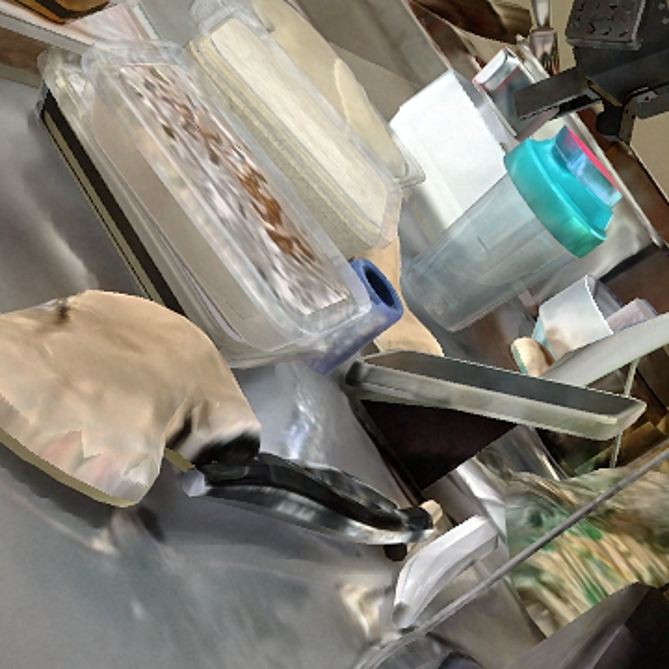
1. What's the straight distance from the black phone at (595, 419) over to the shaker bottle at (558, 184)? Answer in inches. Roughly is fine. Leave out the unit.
10
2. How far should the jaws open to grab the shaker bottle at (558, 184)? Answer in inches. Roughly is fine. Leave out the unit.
3
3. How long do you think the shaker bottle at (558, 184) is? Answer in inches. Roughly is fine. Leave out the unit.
6
